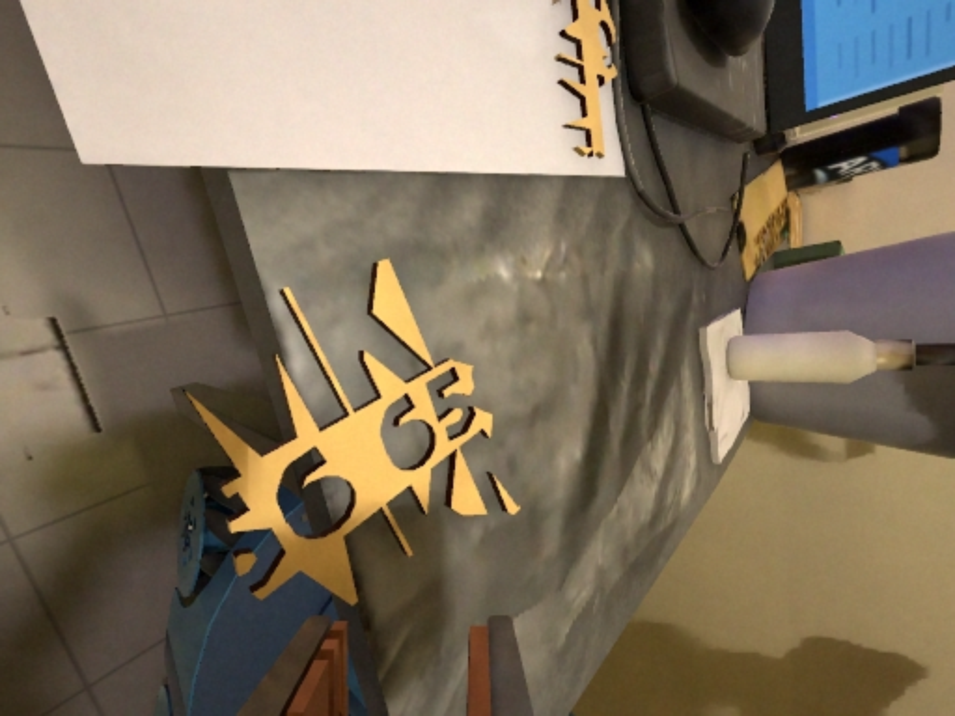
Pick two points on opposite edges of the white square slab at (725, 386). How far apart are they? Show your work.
Real span ~ 11.0 cm
Edge pixels: (720, 315), (730, 447)
Span in pixels = sqrt((730 - 720)**2 + (447 - 315)**2) = 132 px
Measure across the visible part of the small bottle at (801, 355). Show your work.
Real span ~ 3.4 cm
Edge pixels: (801, 334), (801, 382)
Span in pixels = 382 - 334 = 48 px
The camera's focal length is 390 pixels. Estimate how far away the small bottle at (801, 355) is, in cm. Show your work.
Depth = focal length * real span / span in pixels = 390 * 3.4 / 48 = 27.6 cm
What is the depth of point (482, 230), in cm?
12.7
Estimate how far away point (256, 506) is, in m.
0.08
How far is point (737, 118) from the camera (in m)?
0.28
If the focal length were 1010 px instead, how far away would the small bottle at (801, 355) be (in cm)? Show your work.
Depth = focal length * real span / span in pixels = 1010 * 3.4 / 48 = 71.5 cm
